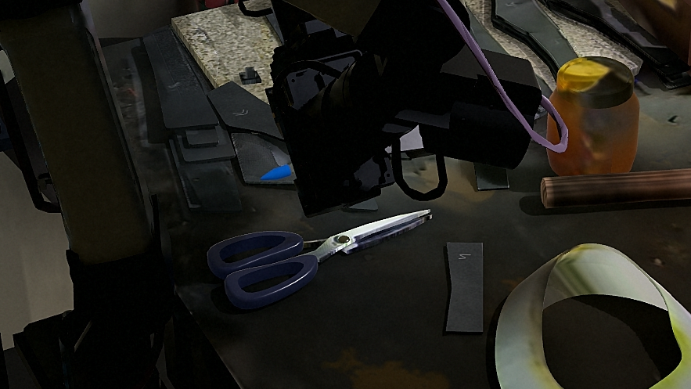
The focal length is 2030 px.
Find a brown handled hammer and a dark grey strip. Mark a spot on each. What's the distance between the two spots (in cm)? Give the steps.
Brown handled hammer: pixel (631, 186), depth ≈ 164.5 cm
Dark grey strip: pixel (467, 318), depth ≈ 153.7 cm
Offset across the image ≈ 17.0 cm
Depth offset = 164.5 - 153.7 = 10.8 cm
Total distance = √(offset across the image² + depth offset²) = √(17.0² + 10.8²) = 20.1 cm
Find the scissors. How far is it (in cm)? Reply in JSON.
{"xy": [240, 299], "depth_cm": 154.3}
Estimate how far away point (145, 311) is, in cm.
134.3
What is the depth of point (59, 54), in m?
1.24
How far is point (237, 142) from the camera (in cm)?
172.2
